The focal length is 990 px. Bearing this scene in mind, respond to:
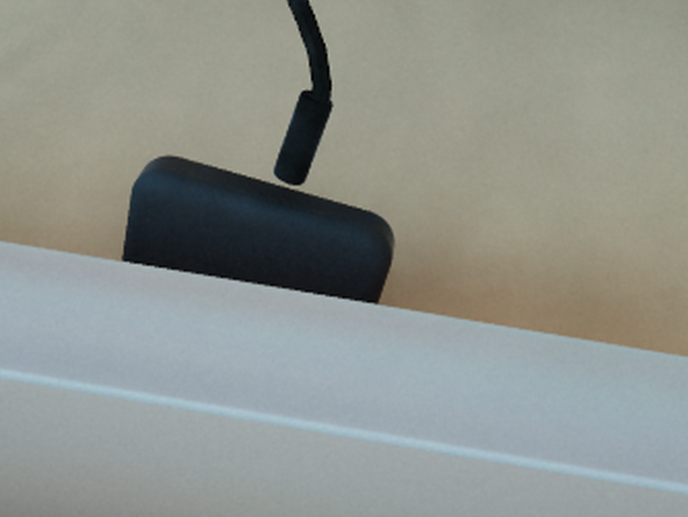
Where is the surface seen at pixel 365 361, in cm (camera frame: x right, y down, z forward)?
(0.4, 1.7, 15.9)

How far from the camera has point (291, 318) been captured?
0.163 m

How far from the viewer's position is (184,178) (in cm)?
19.9

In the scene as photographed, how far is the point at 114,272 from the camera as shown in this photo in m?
0.166

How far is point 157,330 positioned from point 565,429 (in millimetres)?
67

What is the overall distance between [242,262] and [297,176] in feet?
0.075

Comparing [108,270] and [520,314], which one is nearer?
[108,270]

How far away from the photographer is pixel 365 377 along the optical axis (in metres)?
0.156

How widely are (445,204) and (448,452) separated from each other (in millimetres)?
134

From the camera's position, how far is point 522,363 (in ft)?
0.528

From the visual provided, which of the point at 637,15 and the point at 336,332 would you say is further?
the point at 637,15

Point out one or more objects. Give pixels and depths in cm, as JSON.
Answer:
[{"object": "black charging cable", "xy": [305, 120], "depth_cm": 19.1}]

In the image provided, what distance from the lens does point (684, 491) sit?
0.149 meters

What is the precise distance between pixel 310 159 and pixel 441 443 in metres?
0.070

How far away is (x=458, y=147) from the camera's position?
0.292 m

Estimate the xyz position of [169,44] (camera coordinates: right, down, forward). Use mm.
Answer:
(-54, -66, 310)

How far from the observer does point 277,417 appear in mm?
150

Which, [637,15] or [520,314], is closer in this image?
[520,314]
